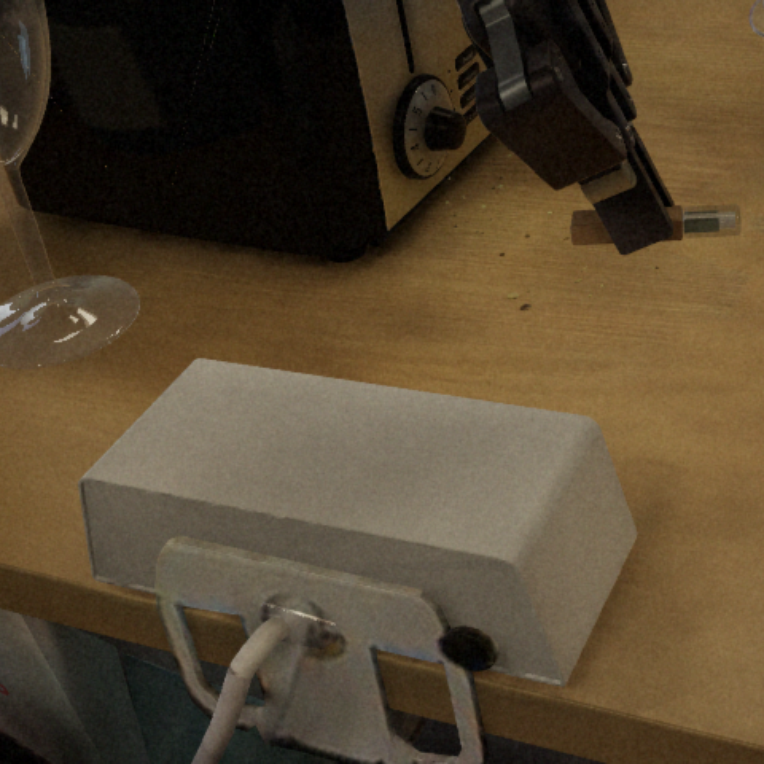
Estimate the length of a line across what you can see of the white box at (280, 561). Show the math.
Physical span ~ 18.9 cm
Opposite edges: (85, 532), (601, 610)
Span in the image = sqrt((601 - 85)**2 + (610 - 532)**2) = 522 px
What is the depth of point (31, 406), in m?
0.639
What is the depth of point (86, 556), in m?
0.551
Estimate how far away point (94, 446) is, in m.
0.609
